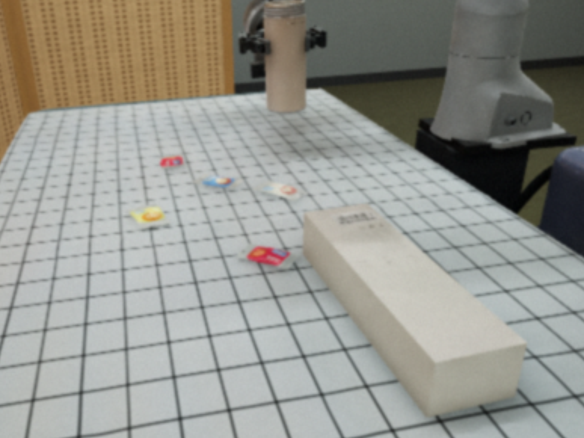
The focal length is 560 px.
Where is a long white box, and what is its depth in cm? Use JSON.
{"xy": [420, 326], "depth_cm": 43.8}
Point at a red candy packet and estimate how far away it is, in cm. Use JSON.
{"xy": [261, 256], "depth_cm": 63.7}
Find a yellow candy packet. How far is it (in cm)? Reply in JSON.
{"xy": [157, 216], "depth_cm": 74.5}
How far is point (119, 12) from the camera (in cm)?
175.4
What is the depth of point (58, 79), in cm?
178.3
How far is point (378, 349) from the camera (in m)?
0.490
